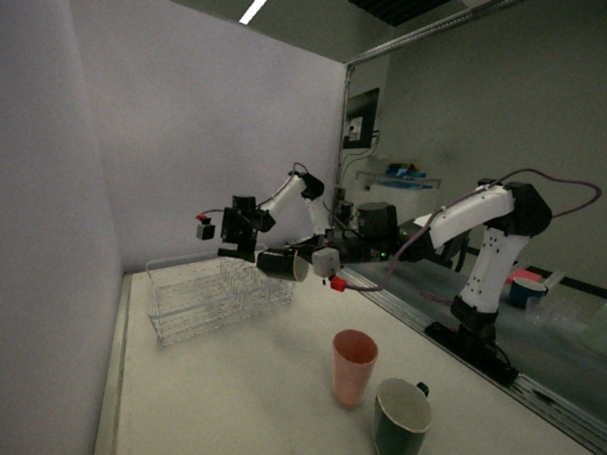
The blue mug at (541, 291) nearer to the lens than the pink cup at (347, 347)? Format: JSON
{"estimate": false}
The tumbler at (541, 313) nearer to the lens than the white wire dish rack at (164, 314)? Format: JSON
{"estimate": false}
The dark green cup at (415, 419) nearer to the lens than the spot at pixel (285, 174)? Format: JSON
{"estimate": true}
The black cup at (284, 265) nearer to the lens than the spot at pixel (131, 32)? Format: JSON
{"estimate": true}
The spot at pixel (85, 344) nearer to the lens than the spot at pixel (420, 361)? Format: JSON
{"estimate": true}
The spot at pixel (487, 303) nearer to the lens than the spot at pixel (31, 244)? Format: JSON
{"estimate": false}
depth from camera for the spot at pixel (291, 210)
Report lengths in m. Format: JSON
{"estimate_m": 1.261}
